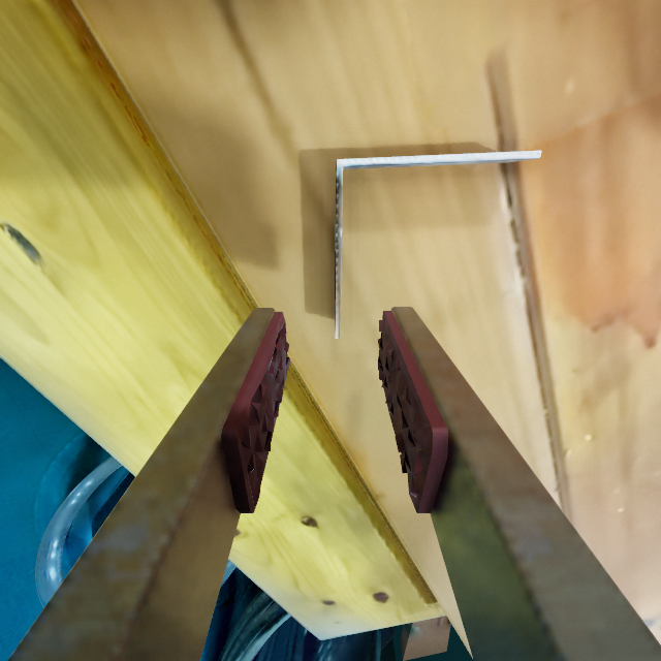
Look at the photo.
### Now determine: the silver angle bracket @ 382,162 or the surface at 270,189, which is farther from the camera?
the surface at 270,189

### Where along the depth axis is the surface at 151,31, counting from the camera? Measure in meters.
0.093 meters

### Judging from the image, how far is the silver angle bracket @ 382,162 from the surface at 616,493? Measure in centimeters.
25.3 centimeters

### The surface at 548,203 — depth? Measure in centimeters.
11.4 centimeters

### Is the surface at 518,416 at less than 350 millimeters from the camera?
yes

